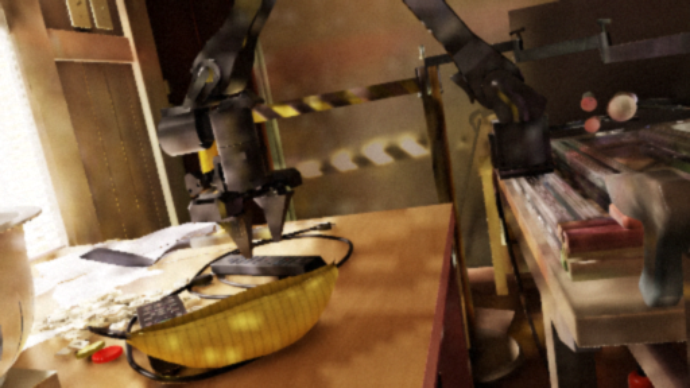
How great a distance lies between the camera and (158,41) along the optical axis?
177.5 cm

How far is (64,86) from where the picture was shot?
132.2 cm

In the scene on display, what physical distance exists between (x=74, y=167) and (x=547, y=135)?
1.156 metres

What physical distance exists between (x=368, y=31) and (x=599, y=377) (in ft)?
5.722

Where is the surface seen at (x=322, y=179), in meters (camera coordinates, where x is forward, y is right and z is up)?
(2.682, -0.116, 0.074)

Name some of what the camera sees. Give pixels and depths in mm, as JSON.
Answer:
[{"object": "yellow pencil case", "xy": [227, 340], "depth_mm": 477}, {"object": "black spatula", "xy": [107, 257], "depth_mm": 902}, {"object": "white paper towel", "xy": [34, 338], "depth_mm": 625}]

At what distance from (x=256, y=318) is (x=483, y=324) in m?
1.691

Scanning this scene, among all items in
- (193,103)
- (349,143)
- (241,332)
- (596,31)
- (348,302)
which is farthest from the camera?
(349,143)

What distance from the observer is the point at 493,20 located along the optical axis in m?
2.333

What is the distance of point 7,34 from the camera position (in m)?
1.162

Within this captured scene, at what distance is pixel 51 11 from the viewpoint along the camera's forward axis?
4.314 ft

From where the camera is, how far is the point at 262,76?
2556 millimetres

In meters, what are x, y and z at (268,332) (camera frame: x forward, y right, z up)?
(0.492, -0.073, -0.132)

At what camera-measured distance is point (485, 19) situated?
2340 millimetres

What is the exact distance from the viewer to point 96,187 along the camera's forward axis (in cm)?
138.8

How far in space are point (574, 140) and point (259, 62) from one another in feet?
6.550

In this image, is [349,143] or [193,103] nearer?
[193,103]

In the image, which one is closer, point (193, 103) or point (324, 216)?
point (193, 103)
